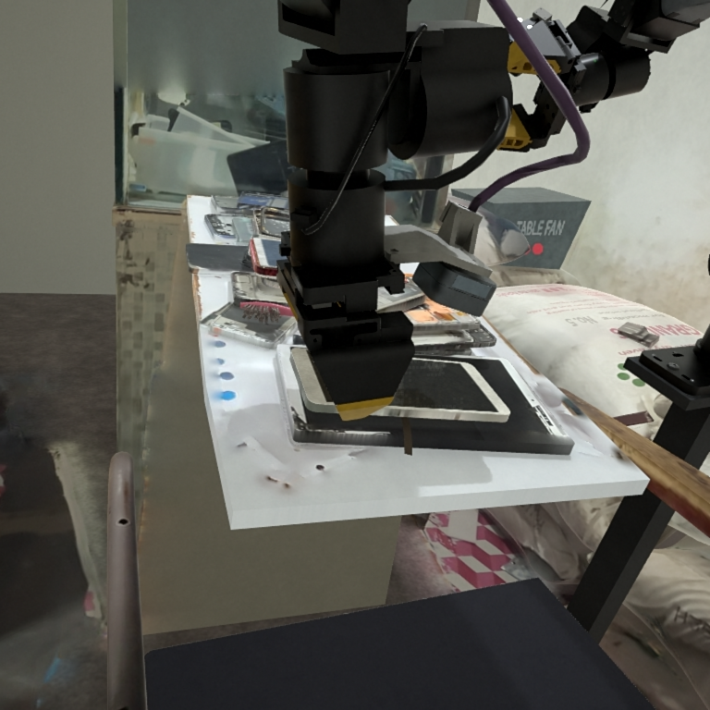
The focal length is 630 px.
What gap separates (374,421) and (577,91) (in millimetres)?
513

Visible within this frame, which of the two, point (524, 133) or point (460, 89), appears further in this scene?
point (524, 133)

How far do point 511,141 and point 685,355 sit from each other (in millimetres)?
339

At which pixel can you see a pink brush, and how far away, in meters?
(249, 310), 0.557 meters

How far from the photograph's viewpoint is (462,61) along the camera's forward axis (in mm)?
344

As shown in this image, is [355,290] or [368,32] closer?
[368,32]

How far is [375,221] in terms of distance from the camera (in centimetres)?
35.9

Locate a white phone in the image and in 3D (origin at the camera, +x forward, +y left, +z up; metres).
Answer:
[467,397], at (0.446, -0.080, -0.030)

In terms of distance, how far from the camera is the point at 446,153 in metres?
0.37

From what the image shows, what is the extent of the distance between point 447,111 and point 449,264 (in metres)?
0.09

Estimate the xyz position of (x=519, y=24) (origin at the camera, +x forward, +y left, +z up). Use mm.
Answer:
(252, -66, 132)

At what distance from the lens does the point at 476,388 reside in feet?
1.52

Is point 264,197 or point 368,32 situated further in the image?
point 264,197

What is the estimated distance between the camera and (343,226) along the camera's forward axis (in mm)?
349

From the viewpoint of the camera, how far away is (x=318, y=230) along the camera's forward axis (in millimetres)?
352

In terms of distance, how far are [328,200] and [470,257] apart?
10.6 centimetres

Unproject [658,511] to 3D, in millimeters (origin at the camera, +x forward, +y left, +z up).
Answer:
(737, -355, -183)

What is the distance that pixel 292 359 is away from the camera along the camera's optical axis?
0.44m

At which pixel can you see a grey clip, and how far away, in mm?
[639,332], 1317 mm

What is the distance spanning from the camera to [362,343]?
14.01 inches
